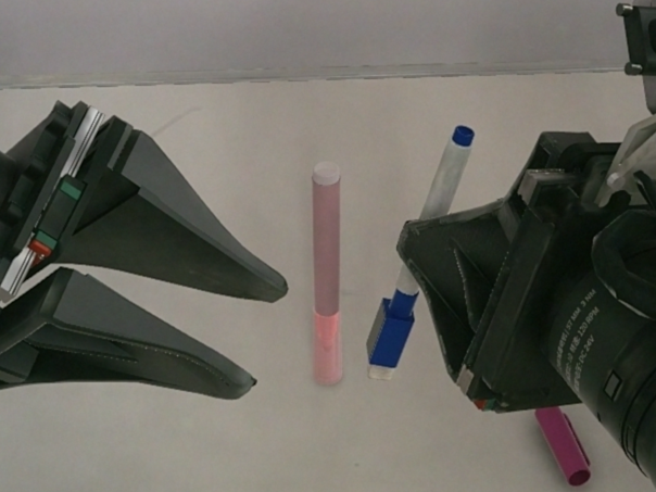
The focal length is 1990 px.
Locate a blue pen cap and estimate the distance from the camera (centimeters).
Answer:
(398, 318), 75.0 centimeters

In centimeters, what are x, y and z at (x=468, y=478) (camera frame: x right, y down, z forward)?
(6.1, 10.0, 85.6)

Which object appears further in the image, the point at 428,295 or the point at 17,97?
the point at 17,97

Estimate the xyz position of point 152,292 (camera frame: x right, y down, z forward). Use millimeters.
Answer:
(-84, 22, 951)

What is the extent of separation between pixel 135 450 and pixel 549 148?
1.031 feet

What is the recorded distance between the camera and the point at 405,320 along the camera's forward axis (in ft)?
2.460

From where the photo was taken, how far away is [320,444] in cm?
87.2

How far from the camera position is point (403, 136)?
104.7 centimetres

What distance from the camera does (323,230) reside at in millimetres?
844

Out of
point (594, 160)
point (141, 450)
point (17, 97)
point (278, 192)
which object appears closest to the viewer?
point (594, 160)

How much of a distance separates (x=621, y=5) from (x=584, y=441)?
0.323 meters

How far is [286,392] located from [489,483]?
10.5 cm

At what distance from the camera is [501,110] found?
1064mm

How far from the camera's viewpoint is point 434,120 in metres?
1.058

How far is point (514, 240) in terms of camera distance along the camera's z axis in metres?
0.643

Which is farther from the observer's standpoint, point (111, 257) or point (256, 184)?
point (256, 184)

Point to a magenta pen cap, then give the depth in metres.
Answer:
(575, 458), 0.849 metres

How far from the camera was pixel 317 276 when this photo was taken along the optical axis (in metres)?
0.862

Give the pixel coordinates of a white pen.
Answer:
(442, 187)

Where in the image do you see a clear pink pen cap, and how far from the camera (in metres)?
(322,329), 0.880 metres

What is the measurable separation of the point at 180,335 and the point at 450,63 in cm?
47.8
